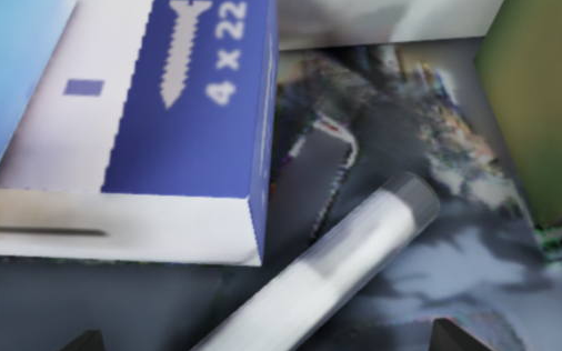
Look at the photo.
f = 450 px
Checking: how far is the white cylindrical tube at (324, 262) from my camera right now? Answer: In camera coordinates, the white cylindrical tube at (324, 262) has a depth of 11.8 centimetres.
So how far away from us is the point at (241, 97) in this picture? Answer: The point at (241, 97) lies at roughly 10.2 centimetres from the camera.
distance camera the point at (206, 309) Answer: The estimated depth of the point at (206, 309) from the camera is 13.1 centimetres.
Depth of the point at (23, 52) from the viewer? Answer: The image puts the point at (23, 52) at a depth of 9.3 centimetres.
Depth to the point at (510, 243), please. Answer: Seen from the camera, the point at (510, 243) lies at a depth of 13.8 centimetres.
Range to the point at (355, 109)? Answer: The range from the camera to the point at (355, 109) is 16.1 centimetres.
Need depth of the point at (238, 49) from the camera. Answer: The camera is separated from the point at (238, 49) by 10.8 centimetres.
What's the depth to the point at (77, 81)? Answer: The point at (77, 81) lies at roughly 10.5 centimetres from the camera.
